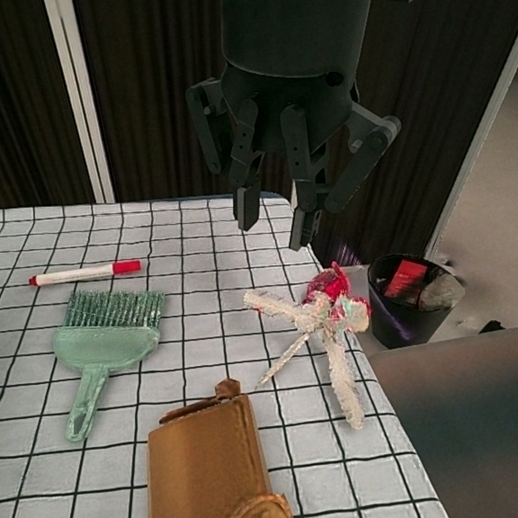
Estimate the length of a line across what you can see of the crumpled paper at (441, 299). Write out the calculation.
Physical span ~ 8.3 cm
Edge pixels: (428, 285), (451, 309)
Span in pixels = sqrt((451 - 428)**2 + (309 - 285)**2) = 33 px
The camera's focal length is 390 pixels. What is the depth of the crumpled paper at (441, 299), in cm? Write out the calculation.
Distance = focal length * physical span / span in pixels = 390 * 8.3 / 33 = 98.1 cm
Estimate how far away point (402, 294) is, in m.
1.017
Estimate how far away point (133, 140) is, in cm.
87.6
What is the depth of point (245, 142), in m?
0.244
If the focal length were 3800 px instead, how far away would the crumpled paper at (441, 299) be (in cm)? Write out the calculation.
Distance = focal length * physical span / span in pixels = 3800 * 8.3 / 33 = 955.8 cm
